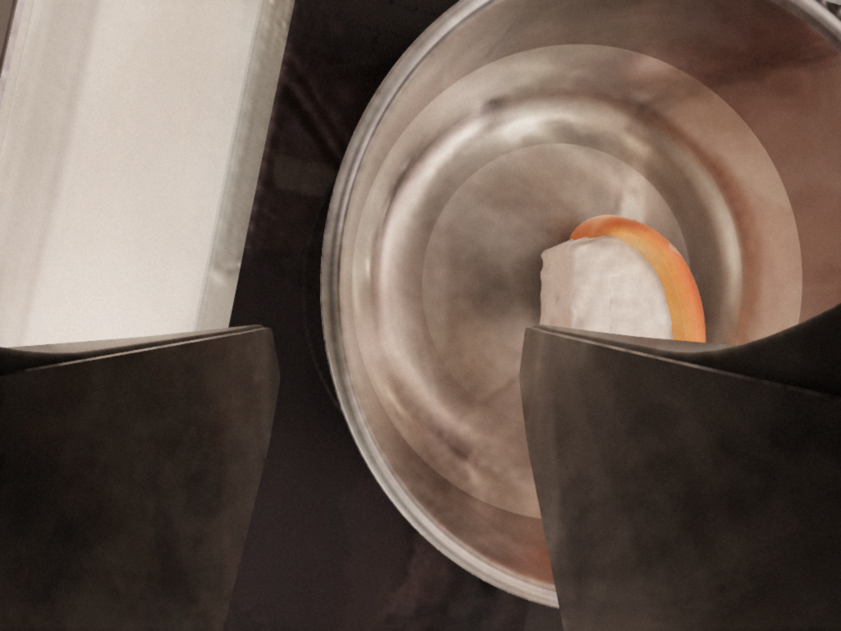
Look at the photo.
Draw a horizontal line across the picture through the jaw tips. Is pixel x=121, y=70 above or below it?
Above
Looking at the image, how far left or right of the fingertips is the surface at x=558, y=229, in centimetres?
right 3.6
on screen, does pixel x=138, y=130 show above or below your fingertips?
Above
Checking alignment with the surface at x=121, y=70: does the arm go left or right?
left
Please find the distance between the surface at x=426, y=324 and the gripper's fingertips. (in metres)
0.058
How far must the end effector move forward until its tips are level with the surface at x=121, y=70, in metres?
0.077
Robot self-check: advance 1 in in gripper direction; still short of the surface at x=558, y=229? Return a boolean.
True
